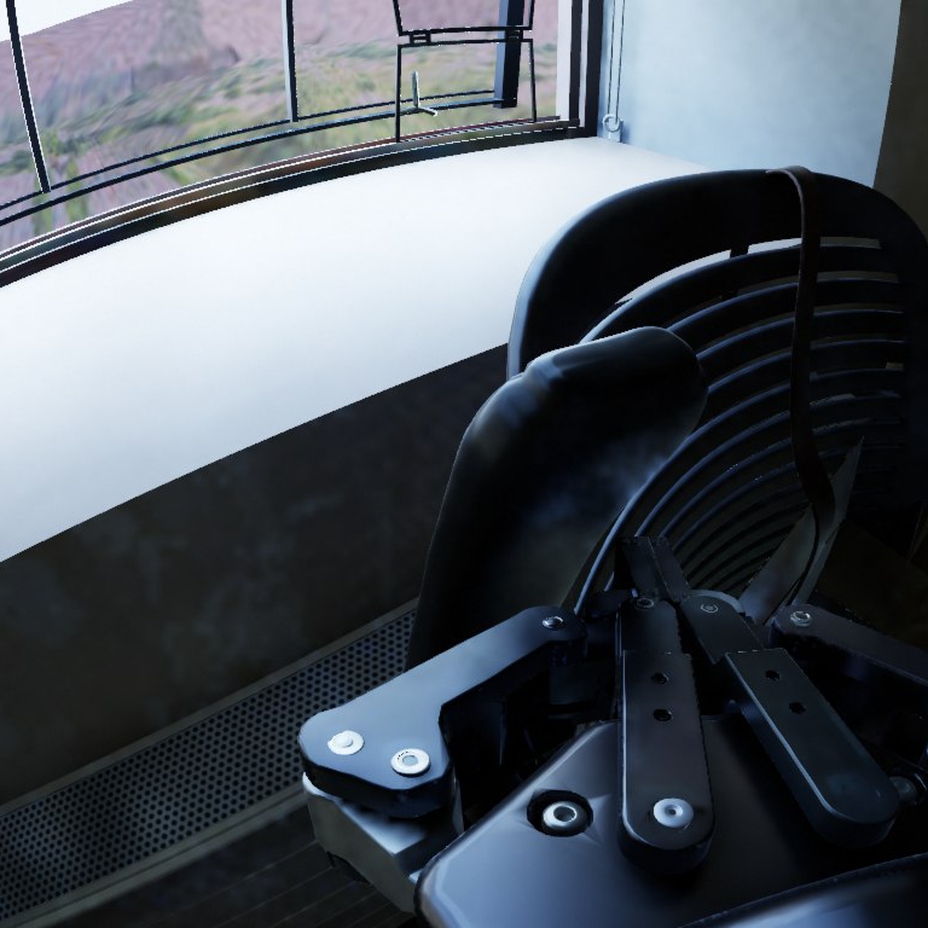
Need the left-right offset of the spot at <837, 413> wrt the fingertips. Report lengths in mm. Use a full sentence.
Seen from the wrist camera, the spot at <837, 413> is offset from the fingertips by 229 millimeters right.
Distance and direction, both horizontal and vertical, from the gripper's aim to the spot at <343, 344> in mm? Use a full sentence.
You point straight at the spot at <343, 344> after moving 148 millimeters left and 36 millimeters up.
Is the dark brown belt near <815, 475> right of the gripper or left of it? Use a full sentence.
With respect to the fingers, the dark brown belt near <815, 475> is located on the right.
How far do you have to raise or lower the gripper, in its own frame, to point straight at the spot at <717, 236> in mm? Use a full sentence.
The up/down offset of the spot at <717, 236> from the tool axis, in the gripper's own frame, is 107 millimeters up.
Based on this wrist cam shot, is the spot at <717, 236> left of where the TCP is now? (yes/no)
No
